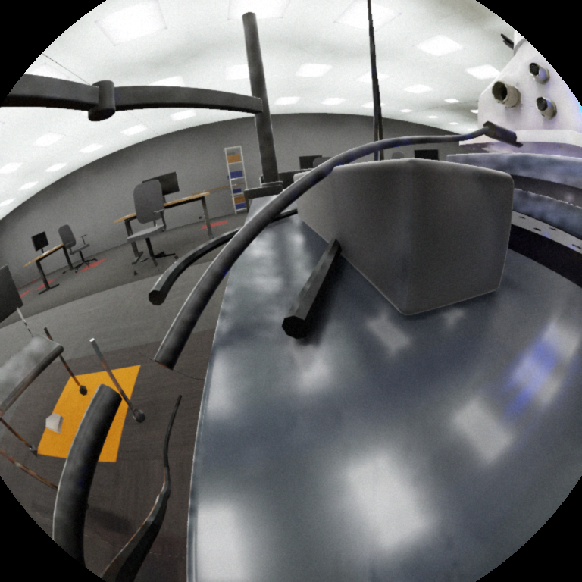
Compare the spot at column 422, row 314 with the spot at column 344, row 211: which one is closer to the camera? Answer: The spot at column 422, row 314.
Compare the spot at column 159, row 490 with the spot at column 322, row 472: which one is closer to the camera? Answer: The spot at column 322, row 472.
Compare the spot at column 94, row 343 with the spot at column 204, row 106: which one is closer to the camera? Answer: The spot at column 204, row 106.
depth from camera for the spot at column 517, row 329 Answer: Approximately 3.9 cm.
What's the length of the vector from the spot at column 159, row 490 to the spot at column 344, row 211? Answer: approx 93.6 cm
